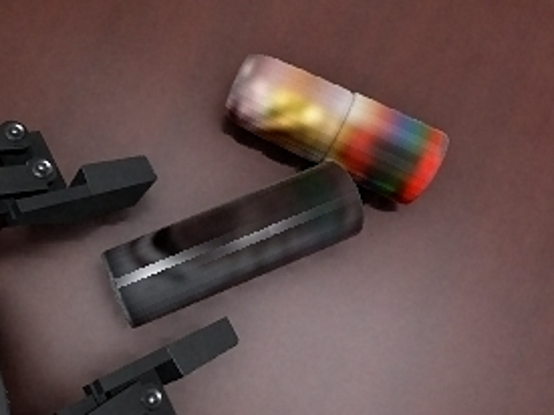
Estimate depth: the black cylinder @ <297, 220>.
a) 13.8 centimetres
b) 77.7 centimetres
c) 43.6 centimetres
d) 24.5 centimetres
a)
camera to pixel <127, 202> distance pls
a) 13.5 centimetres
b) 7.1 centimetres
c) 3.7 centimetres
a)
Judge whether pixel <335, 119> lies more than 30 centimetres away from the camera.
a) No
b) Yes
a)
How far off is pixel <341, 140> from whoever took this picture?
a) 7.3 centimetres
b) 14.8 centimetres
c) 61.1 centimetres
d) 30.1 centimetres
b)
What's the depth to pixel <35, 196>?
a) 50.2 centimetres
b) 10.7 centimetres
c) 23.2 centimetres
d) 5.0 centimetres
b)
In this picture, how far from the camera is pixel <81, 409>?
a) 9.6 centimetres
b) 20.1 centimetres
a)
